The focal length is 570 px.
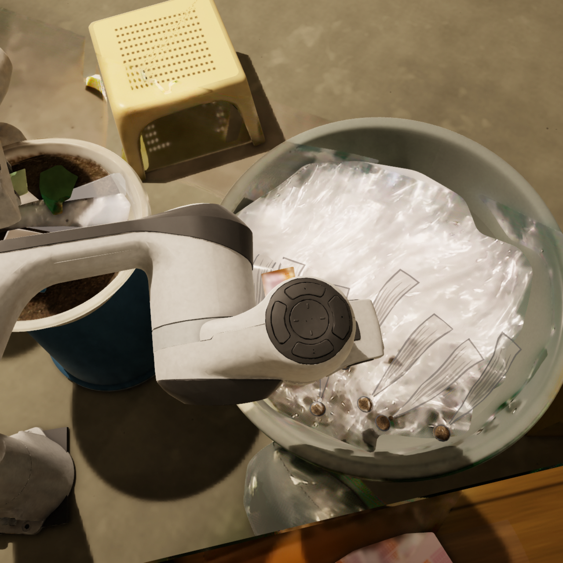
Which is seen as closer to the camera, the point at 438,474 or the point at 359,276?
the point at 438,474

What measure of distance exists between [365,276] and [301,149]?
0.805 ft

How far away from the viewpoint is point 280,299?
445 mm

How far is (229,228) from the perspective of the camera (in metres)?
0.500

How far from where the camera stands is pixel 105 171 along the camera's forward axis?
2.901 feet

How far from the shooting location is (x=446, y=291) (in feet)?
2.939

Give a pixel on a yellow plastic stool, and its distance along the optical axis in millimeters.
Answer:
(156, 48), 1212 millimeters

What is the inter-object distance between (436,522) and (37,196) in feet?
2.380

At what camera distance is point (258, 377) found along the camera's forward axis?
1.560 feet

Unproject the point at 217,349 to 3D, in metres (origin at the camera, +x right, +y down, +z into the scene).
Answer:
(-0.052, 0.055, 0.461)

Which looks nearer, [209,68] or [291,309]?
[291,309]

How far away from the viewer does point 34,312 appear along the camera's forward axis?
80.4 centimetres

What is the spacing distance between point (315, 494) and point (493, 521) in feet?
1.171

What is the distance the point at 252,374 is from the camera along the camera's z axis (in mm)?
470

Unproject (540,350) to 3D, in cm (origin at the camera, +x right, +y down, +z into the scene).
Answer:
(40.3, 10.8, 88.7)

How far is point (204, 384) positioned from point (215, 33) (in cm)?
97.6

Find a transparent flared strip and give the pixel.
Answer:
[412, 351]

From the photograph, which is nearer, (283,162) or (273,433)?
(273,433)

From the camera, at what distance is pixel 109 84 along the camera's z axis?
3.864 ft
